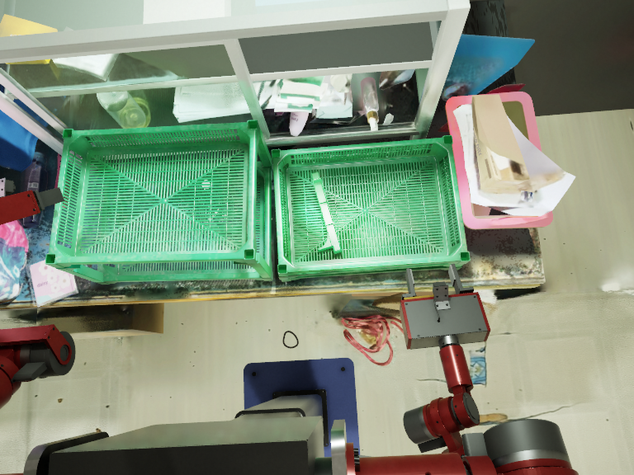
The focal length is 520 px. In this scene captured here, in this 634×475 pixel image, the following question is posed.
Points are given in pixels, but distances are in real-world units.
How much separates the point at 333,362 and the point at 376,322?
219 millimetres

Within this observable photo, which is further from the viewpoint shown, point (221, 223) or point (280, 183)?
point (280, 183)

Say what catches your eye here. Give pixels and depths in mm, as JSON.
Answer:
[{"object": "green tray", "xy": [248, 248], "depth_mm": 1007}, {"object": "brown cardboard box", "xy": [496, 147], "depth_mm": 1064}]

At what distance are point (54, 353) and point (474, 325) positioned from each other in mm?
738

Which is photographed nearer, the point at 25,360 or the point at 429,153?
the point at 25,360

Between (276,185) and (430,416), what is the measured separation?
59.1cm

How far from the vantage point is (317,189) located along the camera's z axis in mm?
1226

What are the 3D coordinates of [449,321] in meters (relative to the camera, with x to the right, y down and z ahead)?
(0.243, 0.154, 0.953)

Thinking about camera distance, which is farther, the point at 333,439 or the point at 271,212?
the point at 271,212

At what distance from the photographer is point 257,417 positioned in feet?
3.60

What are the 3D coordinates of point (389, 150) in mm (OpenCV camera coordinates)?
(167, -201, 1199)

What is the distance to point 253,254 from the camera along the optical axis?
1.00 metres

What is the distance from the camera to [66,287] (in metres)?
1.27

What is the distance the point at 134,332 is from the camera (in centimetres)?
192.7

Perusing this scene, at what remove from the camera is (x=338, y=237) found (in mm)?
1174

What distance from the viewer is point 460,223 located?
3.698ft

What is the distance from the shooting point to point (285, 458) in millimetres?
549

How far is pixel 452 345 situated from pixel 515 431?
0.30 m
